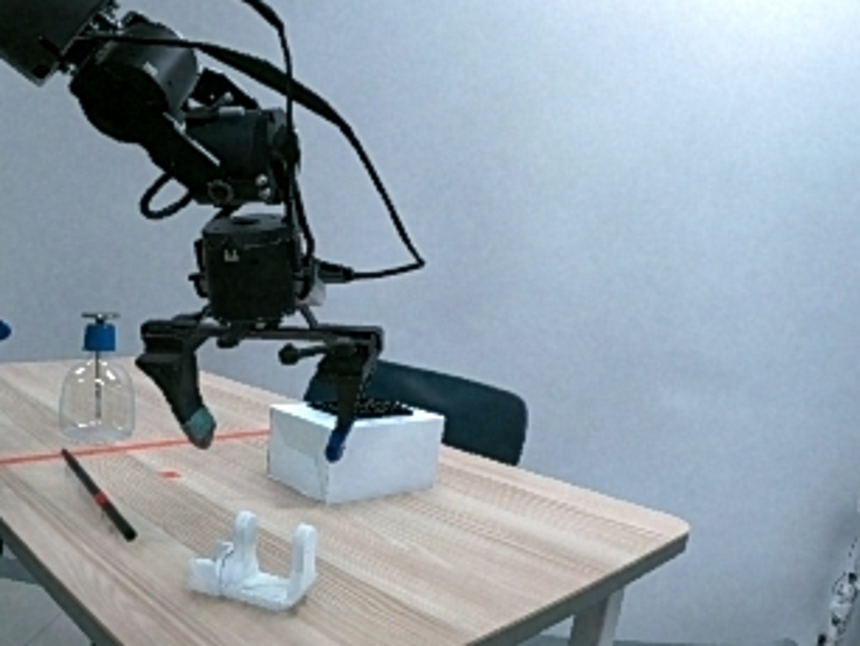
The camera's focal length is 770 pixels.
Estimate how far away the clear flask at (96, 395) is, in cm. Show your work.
Actual size ~ 11.3 cm
Endpoints: (96, 351), (96, 445)
Size in the image = 445 - 351 = 94 px
Distance from the camera = focal length * actual size / size in the image = 770 * 11.3 / 94 = 92.6 cm
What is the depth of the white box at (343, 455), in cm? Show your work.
Actual size ~ 18.4 cm
Endpoints: (267, 453), (438, 458)
Size in the image = sqrt((438 - 267)**2 + (458 - 453)**2) = 171 px
Distance from the camera = focal length * actual size / size in the image = 770 * 18.4 / 171 = 82.9 cm
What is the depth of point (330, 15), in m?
1.649
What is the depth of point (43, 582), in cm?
56.2
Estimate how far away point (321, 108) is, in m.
0.429
